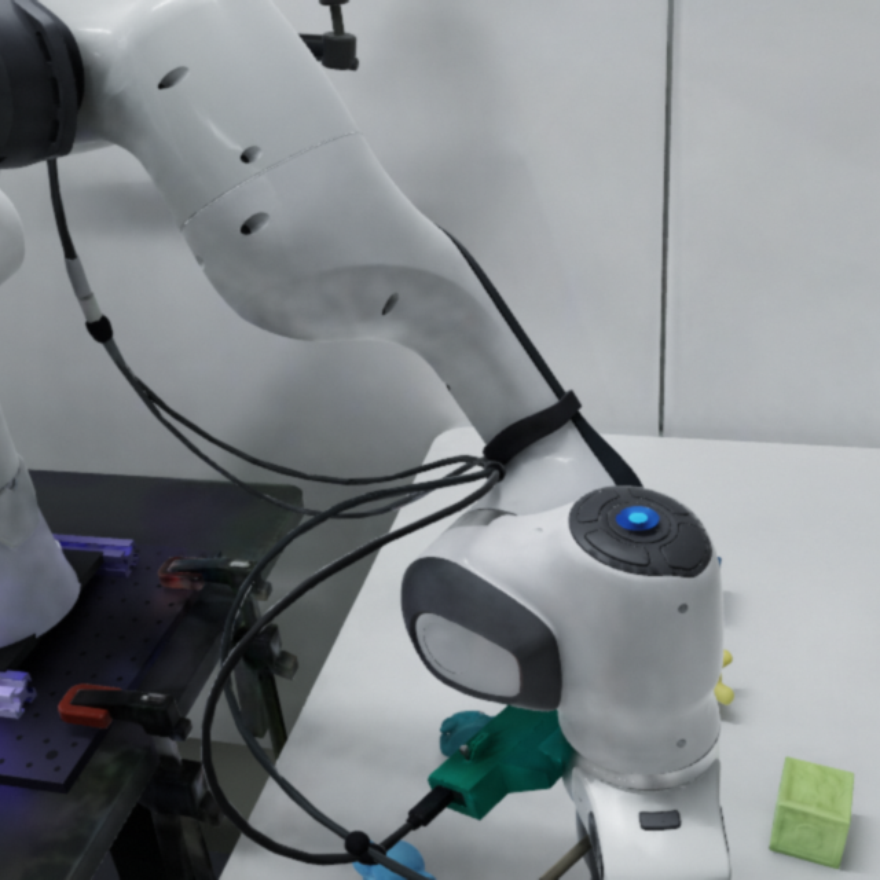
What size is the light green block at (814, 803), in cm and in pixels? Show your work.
Actual size ≈ 7.5 cm
Endpoints: (801, 859), (823, 766)
Size in the image = √((823 - 801)² + (859 - 766)²) = 96 px
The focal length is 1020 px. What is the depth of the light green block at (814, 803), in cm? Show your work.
Distance from the camera = focal length · actual size / size in the image = 1020 · 7.5 / 96 = 79.7 cm
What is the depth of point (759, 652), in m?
1.03
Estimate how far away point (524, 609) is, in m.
0.52
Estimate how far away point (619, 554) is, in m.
0.48
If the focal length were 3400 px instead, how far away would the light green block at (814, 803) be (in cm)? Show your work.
Distance from the camera = focal length · actual size / size in the image = 3400 · 7.5 / 96 = 265.6 cm
